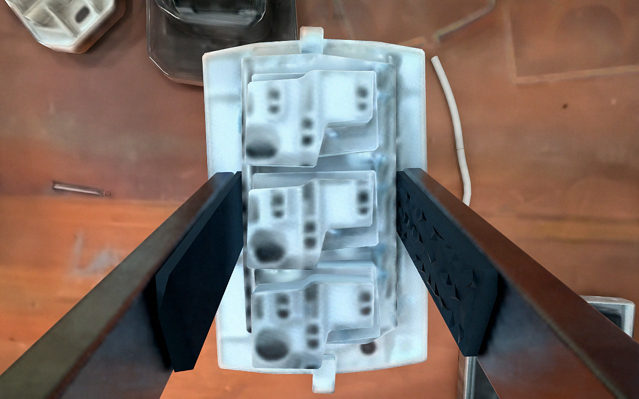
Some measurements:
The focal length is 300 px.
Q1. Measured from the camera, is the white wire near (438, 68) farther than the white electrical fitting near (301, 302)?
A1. Yes.

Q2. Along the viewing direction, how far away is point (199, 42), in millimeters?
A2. Roughly 146 mm.

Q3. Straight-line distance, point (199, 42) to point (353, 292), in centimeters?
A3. Around 13.9 cm, point to point.

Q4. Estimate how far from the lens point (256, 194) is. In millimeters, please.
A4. About 75 mm.

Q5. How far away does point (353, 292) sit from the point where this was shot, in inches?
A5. Its depth is about 3.0 in.

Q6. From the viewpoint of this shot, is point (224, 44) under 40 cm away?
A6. Yes.

